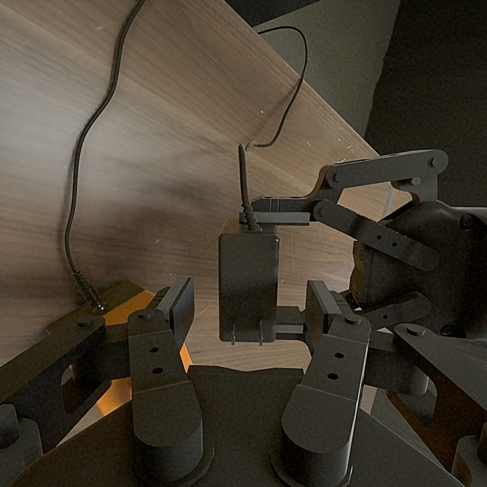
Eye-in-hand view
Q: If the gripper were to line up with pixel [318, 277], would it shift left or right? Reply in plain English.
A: In the photo, pixel [318, 277] is found to the right of the gripper.
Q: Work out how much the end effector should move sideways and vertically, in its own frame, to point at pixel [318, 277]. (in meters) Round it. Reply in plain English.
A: In the end effector's frame, pointing the fingers straight at pixel [318, 277] calls for a shift of 0.10m right and 0.11m down.
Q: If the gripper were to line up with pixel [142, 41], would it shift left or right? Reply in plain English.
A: In the photo, pixel [142, 41] is found to the left of the gripper.
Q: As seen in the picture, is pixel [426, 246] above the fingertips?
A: Yes.
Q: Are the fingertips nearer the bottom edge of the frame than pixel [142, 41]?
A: Yes.
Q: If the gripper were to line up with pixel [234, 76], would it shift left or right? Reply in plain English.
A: In the photo, pixel [234, 76] is found to the left of the gripper.
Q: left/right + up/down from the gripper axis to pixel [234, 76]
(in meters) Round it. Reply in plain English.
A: The sideways and vertical offset from the gripper's axis to pixel [234, 76] is 0.02m left and 0.14m up.
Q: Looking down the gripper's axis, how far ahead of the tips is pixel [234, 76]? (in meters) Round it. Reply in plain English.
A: The approach-axis offset between the TCP and pixel [234, 76] is 0.20m.
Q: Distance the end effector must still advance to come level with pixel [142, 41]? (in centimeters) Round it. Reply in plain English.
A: In the gripper's forward direction, the gap from the tips to pixel [142, 41] measures 14cm.
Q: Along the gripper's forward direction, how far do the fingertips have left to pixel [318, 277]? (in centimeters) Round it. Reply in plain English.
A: Depth-wise, along the approach, pixel [318, 277] lies in front of the fingers by 32cm.
